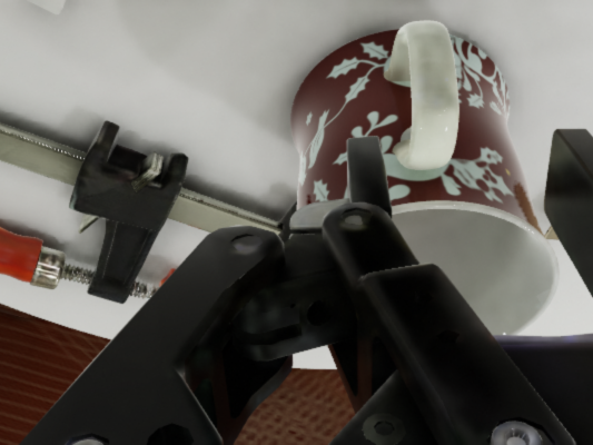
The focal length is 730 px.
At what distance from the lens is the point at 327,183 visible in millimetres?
246

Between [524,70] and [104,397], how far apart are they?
247mm

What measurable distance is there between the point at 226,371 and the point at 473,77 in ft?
0.602

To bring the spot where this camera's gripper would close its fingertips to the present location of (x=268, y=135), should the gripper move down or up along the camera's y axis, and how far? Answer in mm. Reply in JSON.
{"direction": "up", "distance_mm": 26}

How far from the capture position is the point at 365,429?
0.087m

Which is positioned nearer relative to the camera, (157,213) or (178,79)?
(178,79)

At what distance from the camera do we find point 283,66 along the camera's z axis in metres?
0.291

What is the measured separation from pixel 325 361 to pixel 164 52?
247 mm

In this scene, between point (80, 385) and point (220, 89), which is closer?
point (80, 385)

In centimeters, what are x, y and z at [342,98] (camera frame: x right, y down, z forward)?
(1.7, -4.6, 26.8)

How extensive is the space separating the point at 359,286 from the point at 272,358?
0.092 feet

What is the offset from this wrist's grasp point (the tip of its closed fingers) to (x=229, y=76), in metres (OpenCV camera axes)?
(-0.065, -0.047, 0.124)

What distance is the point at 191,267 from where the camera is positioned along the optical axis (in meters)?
0.115

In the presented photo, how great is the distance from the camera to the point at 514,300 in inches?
10.52

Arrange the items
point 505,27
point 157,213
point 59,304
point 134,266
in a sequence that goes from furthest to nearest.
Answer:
point 59,304
point 134,266
point 157,213
point 505,27

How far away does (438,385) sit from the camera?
0.082 meters

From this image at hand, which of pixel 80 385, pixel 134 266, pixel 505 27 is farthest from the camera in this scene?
pixel 134 266

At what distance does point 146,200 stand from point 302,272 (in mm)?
219

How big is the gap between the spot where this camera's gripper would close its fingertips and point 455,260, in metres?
0.136

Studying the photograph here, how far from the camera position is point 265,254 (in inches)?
4.60

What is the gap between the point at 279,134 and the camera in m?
0.318

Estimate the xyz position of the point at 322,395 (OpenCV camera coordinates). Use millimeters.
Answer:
(35, 237, 996)

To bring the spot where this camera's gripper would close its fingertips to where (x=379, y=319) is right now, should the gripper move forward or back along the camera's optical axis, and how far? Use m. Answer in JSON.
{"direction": "back", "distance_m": 0.073}

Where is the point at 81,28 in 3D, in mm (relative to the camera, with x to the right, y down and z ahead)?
(-81, -74, 278)

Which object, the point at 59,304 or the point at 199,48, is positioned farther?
the point at 59,304

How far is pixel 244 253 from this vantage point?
11.7 centimetres

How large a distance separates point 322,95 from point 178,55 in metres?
0.059
